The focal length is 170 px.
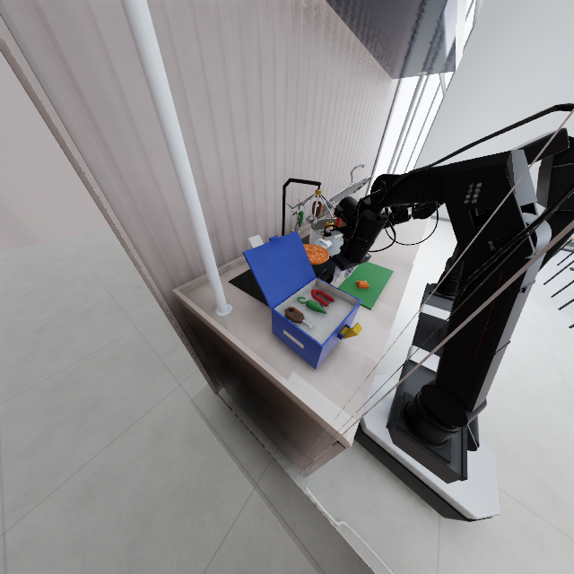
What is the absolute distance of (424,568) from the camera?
752mm

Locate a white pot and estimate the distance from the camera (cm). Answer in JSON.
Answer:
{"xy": [343, 195], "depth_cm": 94.7}

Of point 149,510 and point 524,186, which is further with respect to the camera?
point 149,510

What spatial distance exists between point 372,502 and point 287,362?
1093 millimetres

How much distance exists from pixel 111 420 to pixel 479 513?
6.414ft

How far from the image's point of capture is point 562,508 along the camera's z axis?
895 millimetres

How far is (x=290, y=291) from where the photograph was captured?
0.51m

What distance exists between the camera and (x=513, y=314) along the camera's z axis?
22.5 cm

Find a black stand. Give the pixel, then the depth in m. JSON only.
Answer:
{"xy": [319, 191], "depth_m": 0.572}

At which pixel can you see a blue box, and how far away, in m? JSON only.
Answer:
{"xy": [291, 265], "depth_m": 0.517}

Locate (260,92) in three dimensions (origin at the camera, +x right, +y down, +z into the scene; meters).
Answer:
(-0.096, -0.704, 0.622)

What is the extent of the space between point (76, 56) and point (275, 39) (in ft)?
1.99

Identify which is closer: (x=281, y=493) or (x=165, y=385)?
(x=281, y=493)

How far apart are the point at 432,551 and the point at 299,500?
2.040ft

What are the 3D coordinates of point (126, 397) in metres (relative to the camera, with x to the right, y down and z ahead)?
(-1.122, 0.776, 1.203)

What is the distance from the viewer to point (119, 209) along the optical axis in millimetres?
459

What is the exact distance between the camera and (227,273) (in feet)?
2.52

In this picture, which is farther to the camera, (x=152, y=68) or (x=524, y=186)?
(x=152, y=68)

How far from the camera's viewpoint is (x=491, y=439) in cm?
109.9

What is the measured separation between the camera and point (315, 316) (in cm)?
48.7
